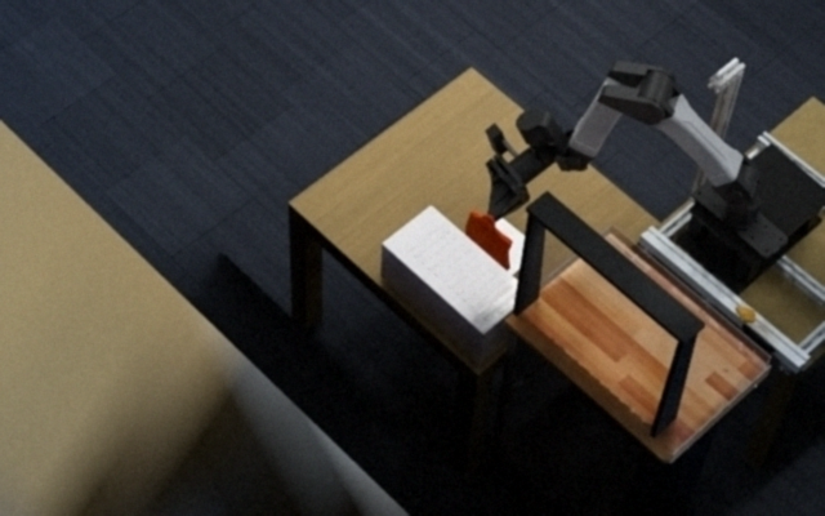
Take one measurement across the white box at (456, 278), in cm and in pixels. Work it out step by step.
True size ≈ 17.7 cm
Edge pixels: (424, 315), (482, 250)
Size in the image = √((482 − 424)² + (315 − 250)²) = 87 px
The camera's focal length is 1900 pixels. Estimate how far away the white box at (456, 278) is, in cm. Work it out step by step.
Depth = focal length × true size / size in the image = 1900 × 17.7 / 87 = 386.6 cm
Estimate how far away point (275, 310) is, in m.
4.299
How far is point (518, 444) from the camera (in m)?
4.088
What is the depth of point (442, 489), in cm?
406.9
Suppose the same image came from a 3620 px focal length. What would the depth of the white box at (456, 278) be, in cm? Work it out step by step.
Depth = focal length × true size / size in the image = 3620 × 17.7 / 87 = 736.5 cm
